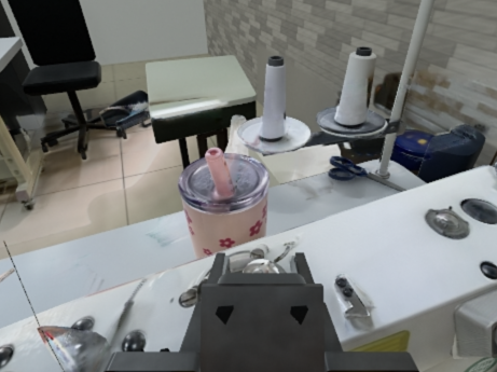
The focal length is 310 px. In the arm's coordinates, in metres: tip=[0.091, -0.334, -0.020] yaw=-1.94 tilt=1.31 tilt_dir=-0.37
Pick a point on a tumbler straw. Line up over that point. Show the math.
Tumbler straw: pixel (212, 161)
Going straight down, the gripper lands at: (260, 271)
Error right in the image ≈ -0.040 m
Error up in the image ≈ 0.117 m
Image right, in the arm's axes = (cos(yaw), sin(yaw)) = (cos(-1.94), sin(-1.94)) = (-0.361, -0.933)
Image up, in the arm's axes = (-sin(yaw), cos(yaw)) = (0.933, -0.361)
Move = error right * image right + error up * image up = -0.040 * (-0.361, -0.933) + 0.117 * (0.933, -0.361) = (0.124, -0.005) m
New position = tip + move = (0.091, -0.334) + (0.124, -0.005) = (0.215, -0.339) m
Length of the move = sqrt(0.124^2 + (-0.005)^2) = 0.124 m
Lined up before moving (within 0.02 m)? 0.124 >= 0.02, so no
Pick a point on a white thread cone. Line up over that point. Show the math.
White thread cone: pixel (272, 108)
Going straight down, the gripper lands at: (260, 271)
Error right in the image ≈ 0.020 m
Error up in the image ≈ 0.330 m
Image right, in the arm's axes = (cos(yaw), sin(yaw)) = (cos(-1.94), sin(-1.94)) = (-0.361, -0.933)
Image up, in the arm's axes = (-sin(yaw), cos(yaw)) = (0.933, -0.361)
Move = error right * image right + error up * image up = 0.020 * (-0.361, -0.933) + 0.330 * (0.933, -0.361) = (0.301, -0.138) m
New position = tip + move = (0.091, -0.334) + (0.301, -0.138) = (0.392, -0.472) m
Length of the move = sqrt(0.301^2 + (-0.138)^2) = 0.331 m
Lined up before moving (within 0.02 m)? 0.331 >= 0.02, so no
